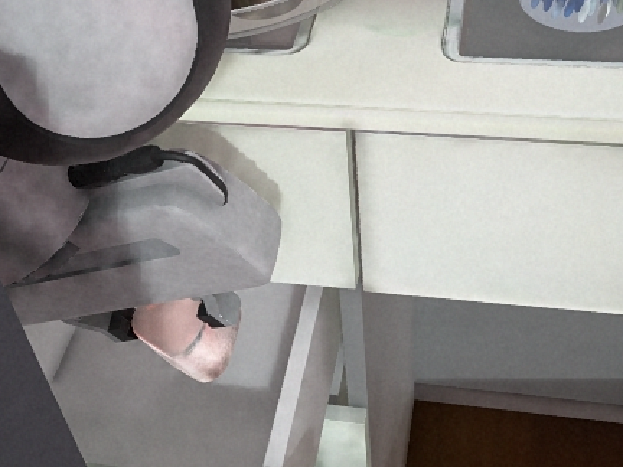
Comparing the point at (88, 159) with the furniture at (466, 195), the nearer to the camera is the point at (88, 159).
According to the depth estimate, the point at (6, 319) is 0.23 m from the camera.
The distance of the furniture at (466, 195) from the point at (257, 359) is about 0.26 m.
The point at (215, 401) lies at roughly 0.70 m from the camera.
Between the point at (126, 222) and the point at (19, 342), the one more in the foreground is the point at (19, 342).
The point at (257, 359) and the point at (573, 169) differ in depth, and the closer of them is the point at (573, 169).
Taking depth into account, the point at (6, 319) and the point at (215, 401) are 0.48 m apart.
